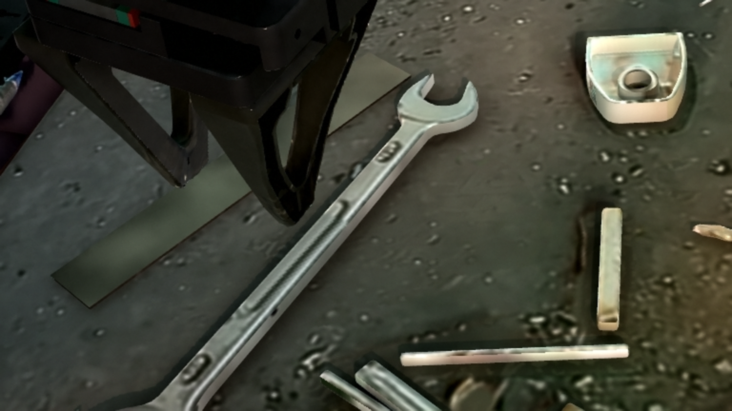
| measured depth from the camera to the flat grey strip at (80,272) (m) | 0.477 |
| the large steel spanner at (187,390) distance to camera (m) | 0.427 |
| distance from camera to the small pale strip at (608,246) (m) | 0.449 |
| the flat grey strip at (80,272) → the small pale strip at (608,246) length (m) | 0.174 |
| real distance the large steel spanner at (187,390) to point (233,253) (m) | 0.064 |
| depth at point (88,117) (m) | 0.540 |
